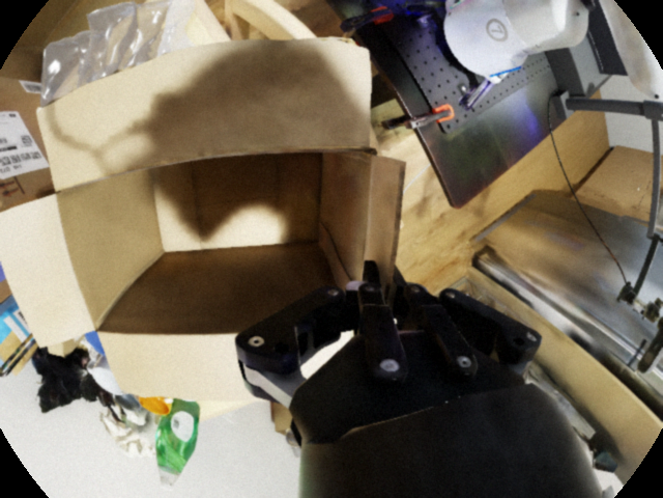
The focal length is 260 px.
Query: Please determine how far apart the spot at pixel (134, 320) and the green dish soap bottle seen at (168, 439) are. Round it.
Result: 42 cm
Query: What's the camera's distance to the spot at pixel (419, 280)? Round it.
Result: 151 cm
Query: distance camera the green dish soap bottle seen at (168, 439)
Round it.
Result: 40 cm
Query: Pick the farther one: the spot at pixel (166, 295) or the spot at pixel (445, 160).
Result: The spot at pixel (445, 160)
Query: Where along the depth axis is the spot at pixel (328, 17), counting from the camera? Round it.
Result: 90 cm
